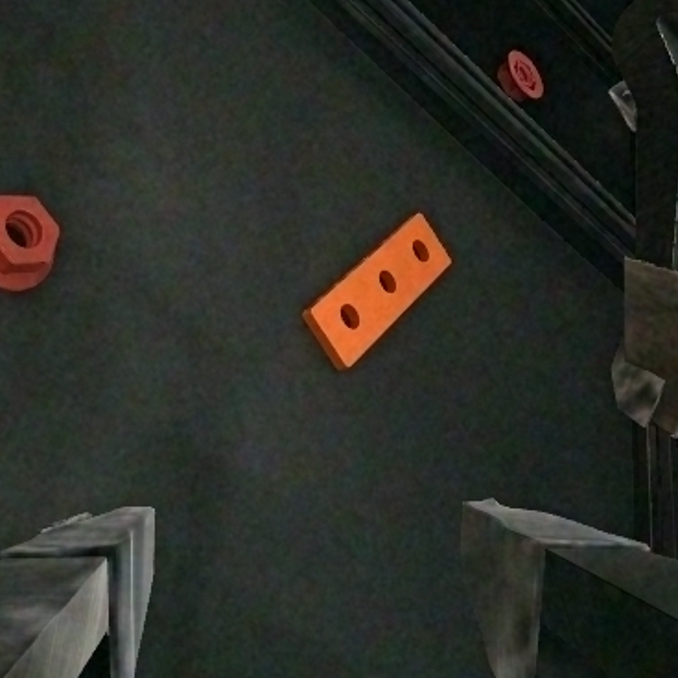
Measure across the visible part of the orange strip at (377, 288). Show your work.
Physical span ≈ 3.1 cm
Endpoints: (356, 265), (399, 314)
Apparent span = sqrt((399 - 356)^2 + (314 - 265)^2) = 65 px
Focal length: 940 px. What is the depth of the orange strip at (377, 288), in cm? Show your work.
Distance from the camera = focal length * physical span / apparent span = 940 * 3.1 / 65 = 44.8 cm
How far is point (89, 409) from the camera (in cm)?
31.3
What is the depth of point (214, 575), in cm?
31.8
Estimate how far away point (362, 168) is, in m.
0.47
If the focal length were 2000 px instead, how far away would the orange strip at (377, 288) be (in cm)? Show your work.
Distance from the camera = focal length * physical span / apparent span = 2000 * 3.1 / 65 = 95.4 cm
